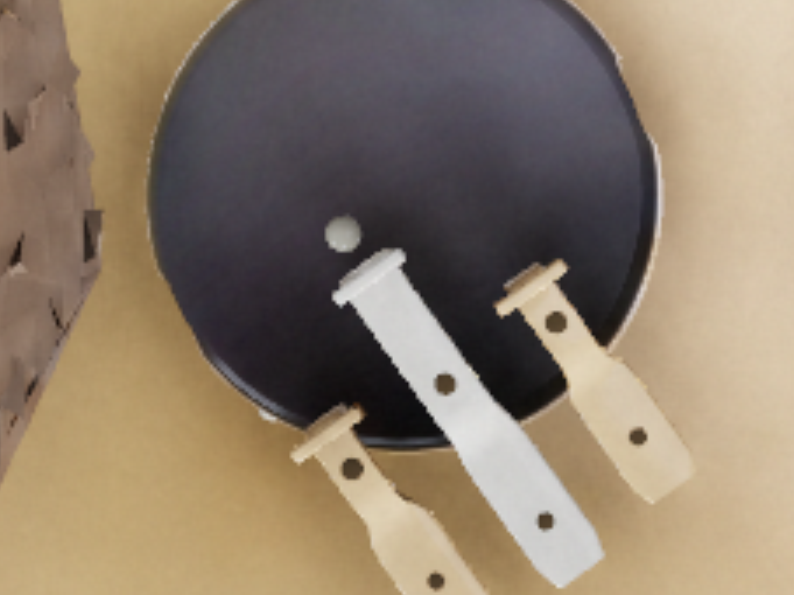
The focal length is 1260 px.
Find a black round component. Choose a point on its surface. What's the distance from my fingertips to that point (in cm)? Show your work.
Where the fingertips would meet: at (482, 93), depth ≈ 8.0 cm
Black round component: at (313, 162), depth ≈ 8.9 cm
Forward = object depth - fingertip depth = 8.9 - 8.0 = 0.9 cm
Right of the fingertips ≈ -1.2 cm
Down from the fingertips ≈ 0.4 cm
Distance = sqrt(forward^2 + right^2 + down^2) = sqrt(0.9^2 + (-1.2)^2 + 0.4^2) = 1.6 cm
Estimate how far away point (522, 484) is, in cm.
8.6
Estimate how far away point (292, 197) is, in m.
0.09
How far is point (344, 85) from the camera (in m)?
0.09
